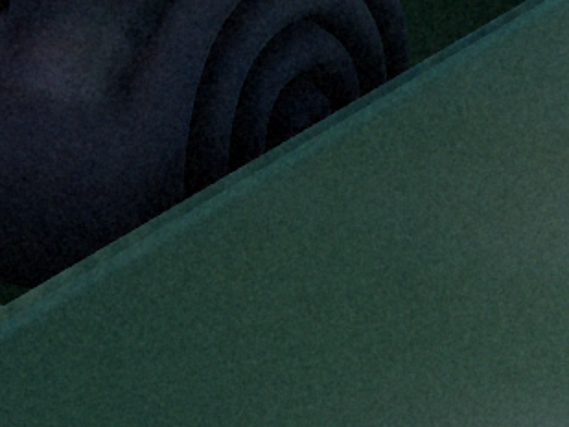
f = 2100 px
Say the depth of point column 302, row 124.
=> 210 millimetres, roughly.
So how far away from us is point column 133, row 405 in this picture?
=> Roughly 172 millimetres from the viewpoint.
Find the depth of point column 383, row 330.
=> Looks like 208 millimetres.
